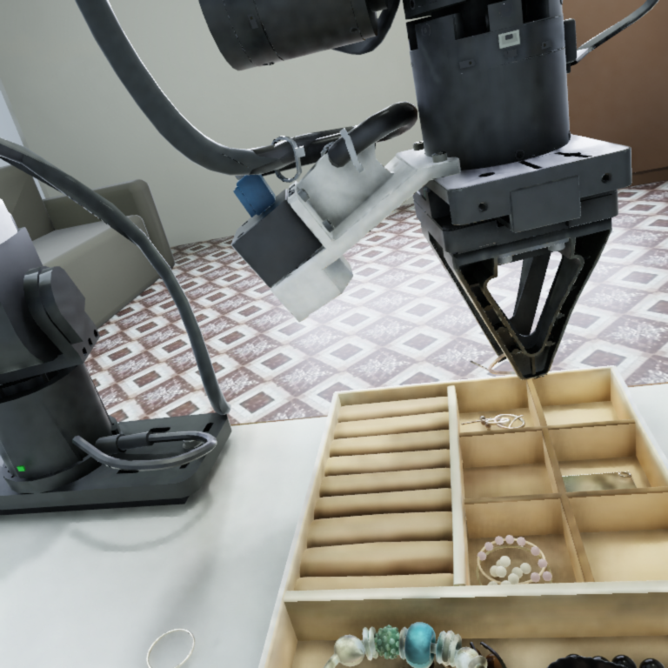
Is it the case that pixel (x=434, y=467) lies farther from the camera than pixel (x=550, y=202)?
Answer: Yep.
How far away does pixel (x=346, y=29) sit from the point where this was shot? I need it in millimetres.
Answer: 221 millimetres.
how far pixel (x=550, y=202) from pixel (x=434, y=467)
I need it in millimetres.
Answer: 137 millimetres.
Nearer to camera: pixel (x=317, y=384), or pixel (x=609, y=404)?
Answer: Pixel (x=609, y=404).
